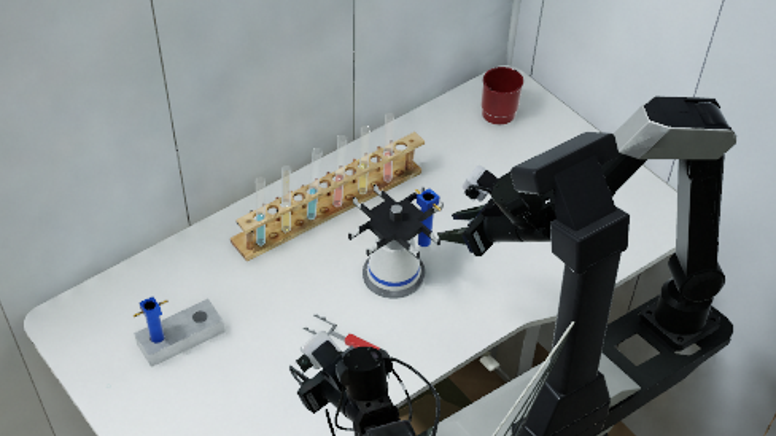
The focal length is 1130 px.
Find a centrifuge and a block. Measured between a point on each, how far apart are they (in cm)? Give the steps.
Centrifuge: pixel (390, 258), depth ≈ 202.2 cm
Block: pixel (183, 331), depth ≈ 201.9 cm
Gap across the image ≈ 39.1 cm
Depth gap = 202.2 − 201.9 = 0.3 cm
Straight-line distance = √(gap across the image² + depth gap²) = √(39.1² + 0.3²) = 39.1 cm
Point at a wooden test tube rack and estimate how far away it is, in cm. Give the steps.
Location: (326, 201)
Opposite edges: (232, 244), (414, 152)
Size in pixels = √((414 − 232)² + (244 − 152)²) = 204 px
True size ≈ 40.3 cm
Distance = focal length × true size / size in pixels = 1130 × 40.3 / 204 = 223.2 cm
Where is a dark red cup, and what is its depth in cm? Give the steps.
Location: (501, 94)
Opposite edges: (499, 125), (503, 67)
Size in pixels = √((503 − 499)² + (125 − 67)²) = 58 px
True size ≈ 11.6 cm
Distance = focal length × true size / size in pixels = 1130 × 11.6 / 58 = 226.0 cm
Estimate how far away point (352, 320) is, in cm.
205.5
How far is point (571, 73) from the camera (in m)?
2.281
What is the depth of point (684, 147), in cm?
161.7
